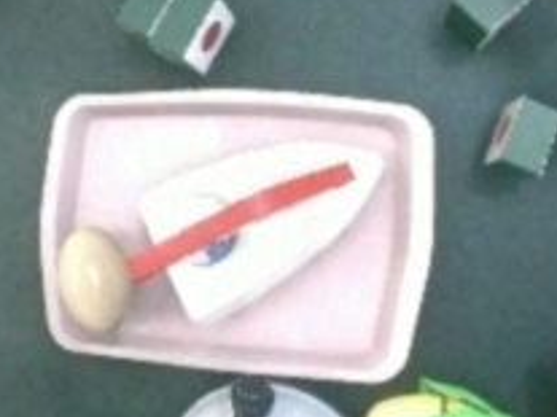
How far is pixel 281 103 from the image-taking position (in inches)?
10.72

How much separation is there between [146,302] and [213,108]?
114 millimetres

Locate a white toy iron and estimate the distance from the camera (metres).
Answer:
(235, 227), 0.207 metres

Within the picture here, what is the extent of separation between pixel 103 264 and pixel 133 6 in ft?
0.44

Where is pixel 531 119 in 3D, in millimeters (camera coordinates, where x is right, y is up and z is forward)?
(117, 47, 227)

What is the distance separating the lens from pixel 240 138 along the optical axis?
285mm

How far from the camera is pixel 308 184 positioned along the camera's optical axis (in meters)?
0.22

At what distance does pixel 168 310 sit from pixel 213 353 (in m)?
0.04

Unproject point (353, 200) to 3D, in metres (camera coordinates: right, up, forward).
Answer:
(0.036, 0.004, 0.252)

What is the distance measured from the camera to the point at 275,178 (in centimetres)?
25.5

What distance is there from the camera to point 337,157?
250 millimetres

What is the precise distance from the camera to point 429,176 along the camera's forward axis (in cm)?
26.1

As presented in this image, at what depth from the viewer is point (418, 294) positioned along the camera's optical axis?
0.858 ft

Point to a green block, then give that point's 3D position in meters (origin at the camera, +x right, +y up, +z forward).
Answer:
(523, 154), at (0.114, 0.029, 0.228)

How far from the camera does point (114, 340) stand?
0.29 meters

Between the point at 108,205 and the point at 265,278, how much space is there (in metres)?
0.11
